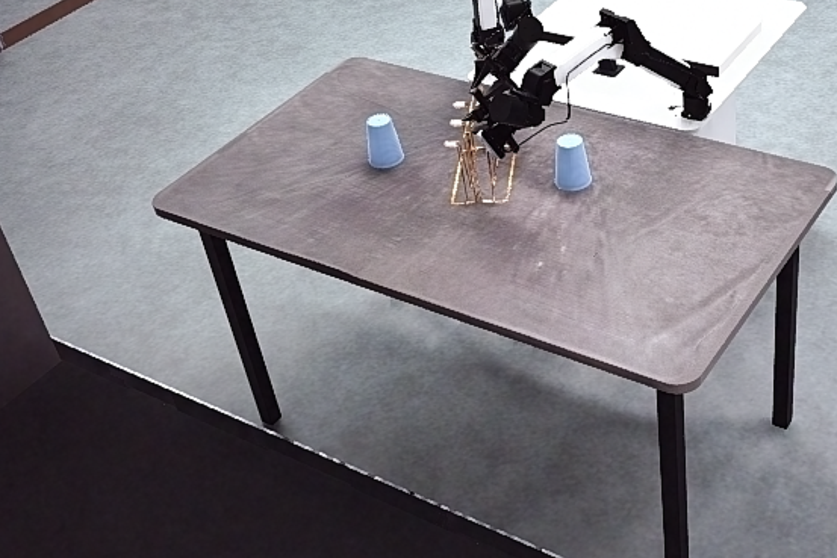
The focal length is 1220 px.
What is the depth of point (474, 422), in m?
3.220
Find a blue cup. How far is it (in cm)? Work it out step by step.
Pixel: (568, 162)
Edge pixels: (573, 134), (573, 190)
Apparent span = 190 − 134 = 56 px
Real span ≈ 12.3 cm
Distance = focal length × real span / apparent span = 1220 × 12.3 / 56 = 268.0 cm
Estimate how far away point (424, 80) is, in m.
3.173
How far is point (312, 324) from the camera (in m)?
3.597
